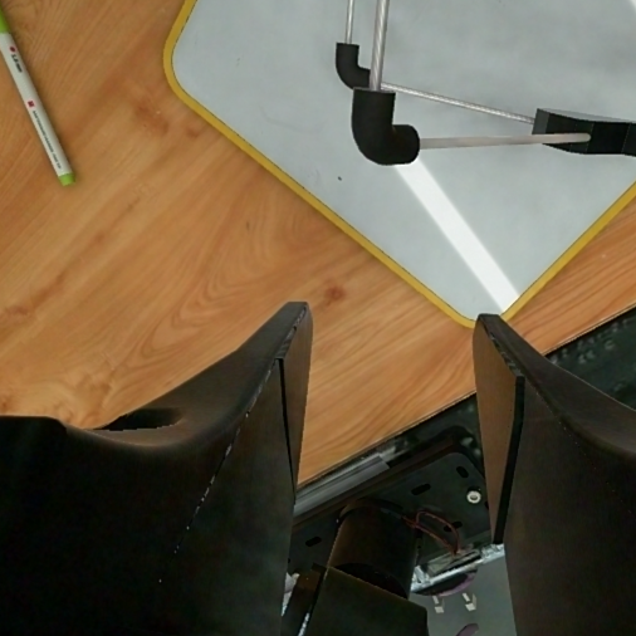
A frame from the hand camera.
Q: Is the gripper more to the left than the point at (210, 53) is? Return JSON.
A: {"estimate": false}
Q: Is the gripper more to the left than the point at (87, 8) is? Return JSON.
A: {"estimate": false}
Q: How far forward of the tool tip is the wire stand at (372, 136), along the tool axis, in mm? Return JSON.
A: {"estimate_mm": 40}
